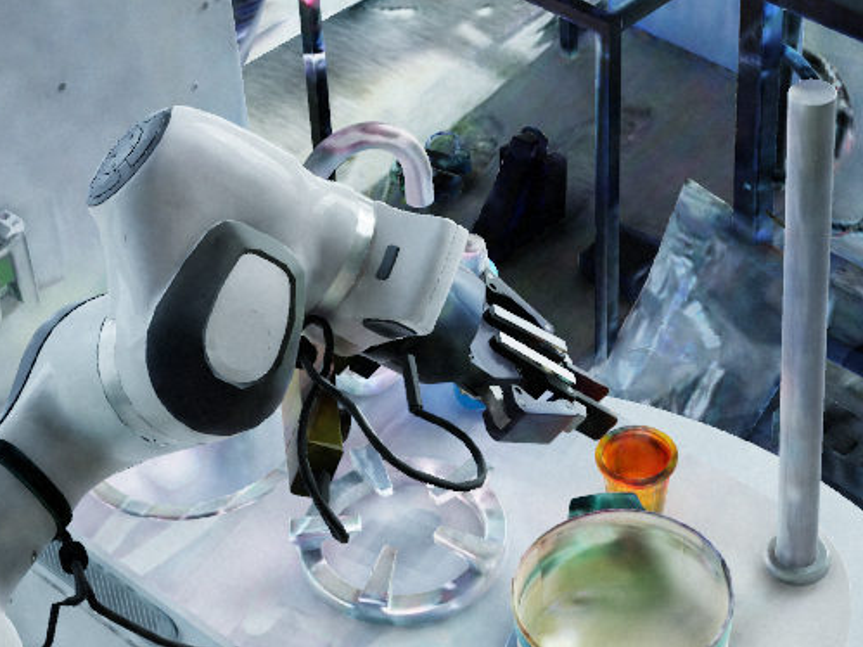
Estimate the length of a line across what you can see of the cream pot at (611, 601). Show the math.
Actual size ≈ 12.6 cm
Opposite edges: (512, 614), (733, 614)
Apparent size = 733 − 512 = 221 px
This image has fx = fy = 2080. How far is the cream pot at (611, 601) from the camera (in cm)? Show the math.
Depth = focal length × actual size ÷ apparent size = 2080 × 12.6 ÷ 221 = 118.6 cm
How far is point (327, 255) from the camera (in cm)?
114.7
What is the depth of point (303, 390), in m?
1.21
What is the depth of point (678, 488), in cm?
135.2
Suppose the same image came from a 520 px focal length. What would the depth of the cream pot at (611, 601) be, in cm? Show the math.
Depth = focal length × actual size ÷ apparent size = 520 × 12.6 ÷ 221 = 29.6 cm
